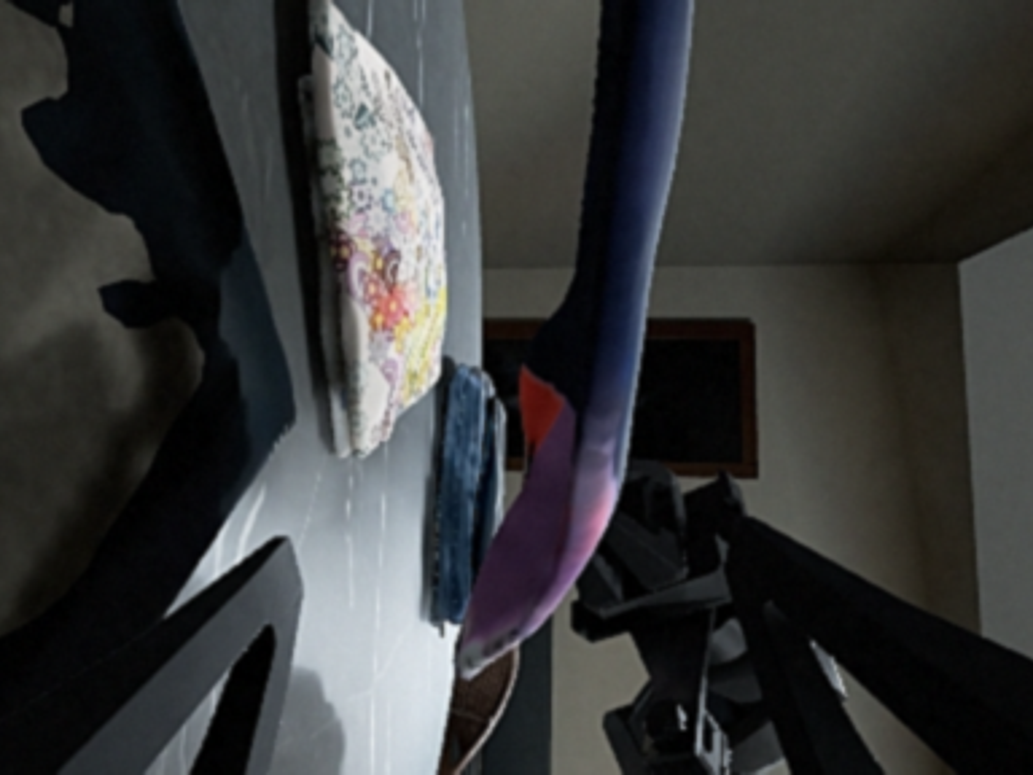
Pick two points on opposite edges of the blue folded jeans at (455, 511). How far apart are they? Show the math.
Actual size ~ 32.0 cm
Endpoints: (442, 624), (473, 366)
Size in pixels = sqrt((473 - 442)**2 + (624 - 366)**2) = 260 px
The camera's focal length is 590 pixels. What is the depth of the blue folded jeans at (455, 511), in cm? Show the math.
Depth = focal length * actual size / size in pixels = 590 * 32.0 / 260 = 72.6 cm
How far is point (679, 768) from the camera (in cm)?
23.5
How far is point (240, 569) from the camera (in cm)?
9.1
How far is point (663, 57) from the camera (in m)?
0.087
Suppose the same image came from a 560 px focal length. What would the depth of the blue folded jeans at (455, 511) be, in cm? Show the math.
Depth = focal length * actual size / size in pixels = 560 * 32.0 / 260 = 68.9 cm
